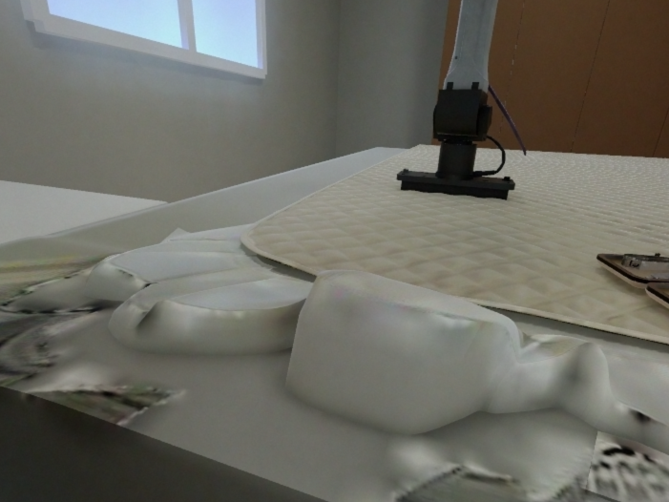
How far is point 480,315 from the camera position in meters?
0.164

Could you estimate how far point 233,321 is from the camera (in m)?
0.204

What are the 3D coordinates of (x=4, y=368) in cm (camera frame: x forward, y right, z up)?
(19.7, -17.8, -6.4)

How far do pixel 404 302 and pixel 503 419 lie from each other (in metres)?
0.074

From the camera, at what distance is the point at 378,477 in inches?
5.43

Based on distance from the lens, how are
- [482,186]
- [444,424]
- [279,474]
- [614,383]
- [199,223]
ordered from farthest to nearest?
1. [482,186]
2. [199,223]
3. [614,383]
4. [444,424]
5. [279,474]

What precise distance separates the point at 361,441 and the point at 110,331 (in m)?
0.172

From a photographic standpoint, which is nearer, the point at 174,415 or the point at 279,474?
the point at 279,474

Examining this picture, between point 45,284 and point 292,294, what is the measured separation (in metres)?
0.220

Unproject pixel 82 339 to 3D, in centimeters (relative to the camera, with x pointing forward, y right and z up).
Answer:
(22.1, -15.3, -5.4)

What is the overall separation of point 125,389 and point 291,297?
0.356ft

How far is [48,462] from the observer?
0.182m

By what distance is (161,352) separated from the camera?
0.205m

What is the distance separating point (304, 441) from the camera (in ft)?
0.501

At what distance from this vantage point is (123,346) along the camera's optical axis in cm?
21.2

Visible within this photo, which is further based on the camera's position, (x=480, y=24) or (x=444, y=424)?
(x=480, y=24)

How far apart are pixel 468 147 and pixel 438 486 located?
573mm

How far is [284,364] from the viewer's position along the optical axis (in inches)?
7.91

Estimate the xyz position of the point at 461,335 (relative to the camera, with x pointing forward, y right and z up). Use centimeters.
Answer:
(15.0, 5.3, -3.5)

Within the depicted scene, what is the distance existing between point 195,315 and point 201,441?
0.072 meters

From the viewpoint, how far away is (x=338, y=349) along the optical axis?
161 millimetres

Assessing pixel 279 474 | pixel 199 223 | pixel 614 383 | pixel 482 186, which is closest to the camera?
pixel 279 474

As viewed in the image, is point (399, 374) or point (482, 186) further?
point (482, 186)
